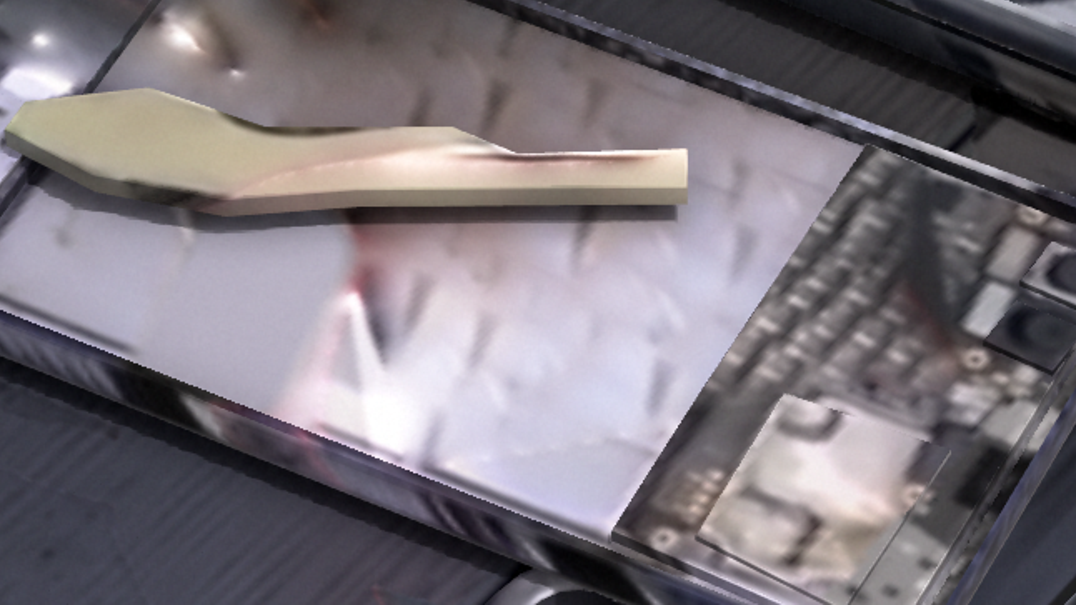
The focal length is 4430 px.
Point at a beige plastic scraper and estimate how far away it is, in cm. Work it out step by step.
Location: (139, 137)
Endpoints: (3, 130), (649, 204)
Span in the image = sqrt((649 - 3)^2 + (204 - 130)^2) = 650 px
Physical span: about 7.9 cm
Distance = focal length * physical span / span in the image = 4430 * 7.9 / 650 = 53.8 cm
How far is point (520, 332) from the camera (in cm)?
52.2
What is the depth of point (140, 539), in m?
0.511
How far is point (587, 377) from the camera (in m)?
0.517
